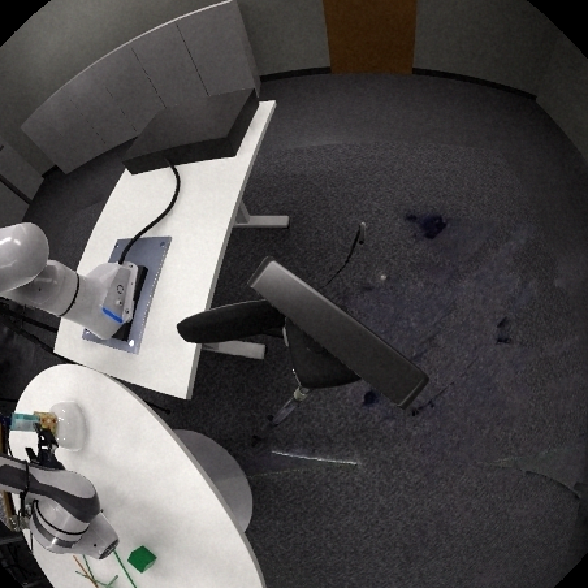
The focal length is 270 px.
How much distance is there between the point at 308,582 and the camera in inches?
30.47

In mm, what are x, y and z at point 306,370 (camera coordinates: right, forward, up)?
(11, 223, -65)

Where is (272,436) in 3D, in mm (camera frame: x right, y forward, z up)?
(-98, 1117, -661)

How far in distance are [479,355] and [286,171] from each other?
163.1 cm

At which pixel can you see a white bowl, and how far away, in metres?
(65, 413), 0.478 metres

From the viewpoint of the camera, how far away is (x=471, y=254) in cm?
129.3

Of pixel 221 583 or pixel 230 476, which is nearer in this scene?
pixel 221 583

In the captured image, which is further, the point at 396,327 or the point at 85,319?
the point at 396,327

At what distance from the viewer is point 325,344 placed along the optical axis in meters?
0.200

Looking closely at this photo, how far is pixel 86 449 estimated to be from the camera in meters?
0.489

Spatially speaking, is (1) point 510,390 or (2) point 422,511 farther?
(1) point 510,390

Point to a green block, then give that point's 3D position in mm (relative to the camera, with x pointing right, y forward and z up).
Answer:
[141,561], at (-359, 320, -624)

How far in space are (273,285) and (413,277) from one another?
125.5cm

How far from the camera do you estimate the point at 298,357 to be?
229mm

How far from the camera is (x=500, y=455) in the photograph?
87.8cm

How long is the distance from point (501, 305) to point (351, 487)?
3.991 ft

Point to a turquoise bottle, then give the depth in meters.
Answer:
(22, 423), 0.343 meters

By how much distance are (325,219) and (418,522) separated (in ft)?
5.589

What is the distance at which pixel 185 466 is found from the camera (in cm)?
45.6

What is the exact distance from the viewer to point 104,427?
1.669 ft
